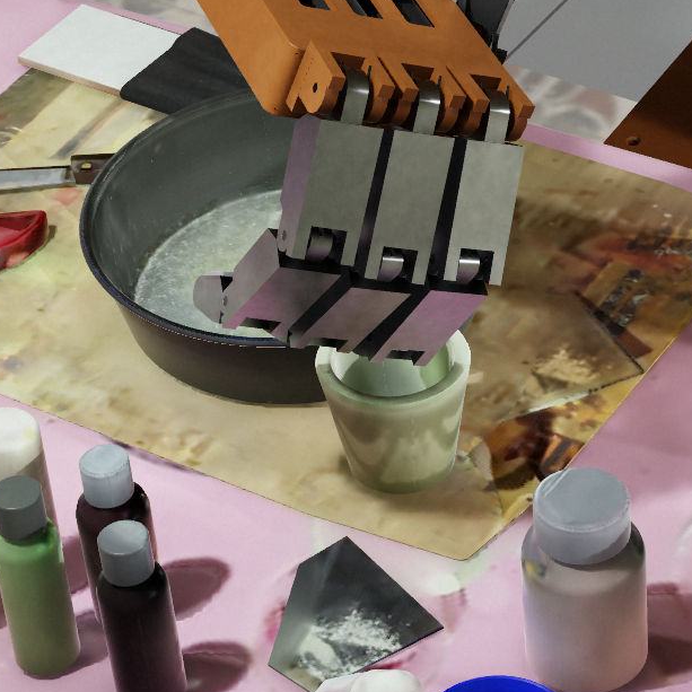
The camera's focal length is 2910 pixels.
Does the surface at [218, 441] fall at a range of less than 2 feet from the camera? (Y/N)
N
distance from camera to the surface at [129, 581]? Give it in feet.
That's 4.3 feet.
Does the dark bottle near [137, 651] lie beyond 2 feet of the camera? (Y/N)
Y
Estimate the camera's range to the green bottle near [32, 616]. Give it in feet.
4.5 feet from the camera.
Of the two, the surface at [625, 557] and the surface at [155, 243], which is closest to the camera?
The surface at [625, 557] is closer to the camera.
